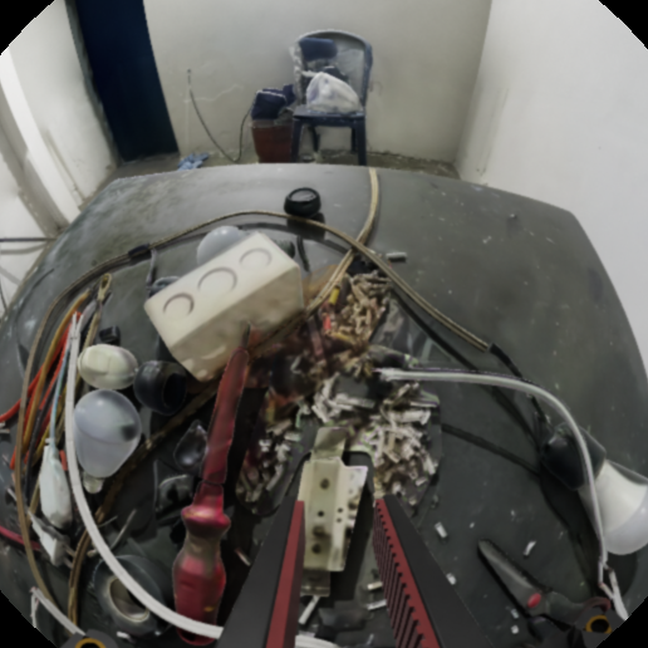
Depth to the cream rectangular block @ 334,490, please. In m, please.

0.146 meters

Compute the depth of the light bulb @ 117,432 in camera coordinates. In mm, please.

144 millimeters

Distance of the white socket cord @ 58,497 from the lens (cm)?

12.9 centimeters

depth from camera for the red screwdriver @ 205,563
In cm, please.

11.1 centimeters

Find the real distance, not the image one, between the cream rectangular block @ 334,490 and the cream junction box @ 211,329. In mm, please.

119 millimeters

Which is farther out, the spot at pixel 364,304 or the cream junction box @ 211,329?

the spot at pixel 364,304

